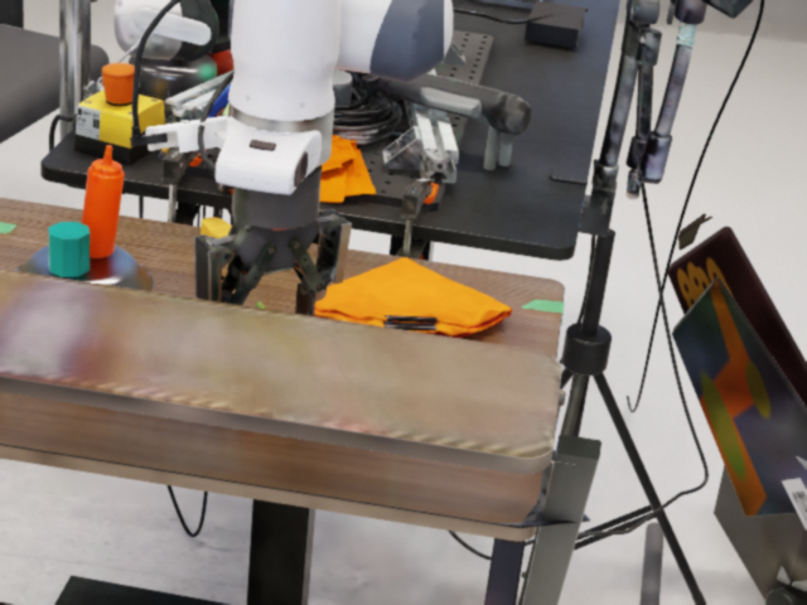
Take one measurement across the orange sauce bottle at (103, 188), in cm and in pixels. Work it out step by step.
Real span ≈ 11.3 cm
Edges: (95, 258), (109, 145)
Span in the image = √((109 − 95)² + (258 − 145)²) = 114 px
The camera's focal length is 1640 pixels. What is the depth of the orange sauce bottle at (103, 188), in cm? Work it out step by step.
Distance = focal length × real span ÷ span in the image = 1640 × 11.3 ÷ 114 = 162.6 cm
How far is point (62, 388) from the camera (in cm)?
118.5
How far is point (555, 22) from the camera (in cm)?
235.0
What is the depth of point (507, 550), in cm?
164.2
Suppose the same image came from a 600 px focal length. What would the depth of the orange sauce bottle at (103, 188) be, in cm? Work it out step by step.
Distance = focal length × real span ÷ span in the image = 600 × 11.3 ÷ 114 = 59.5 cm
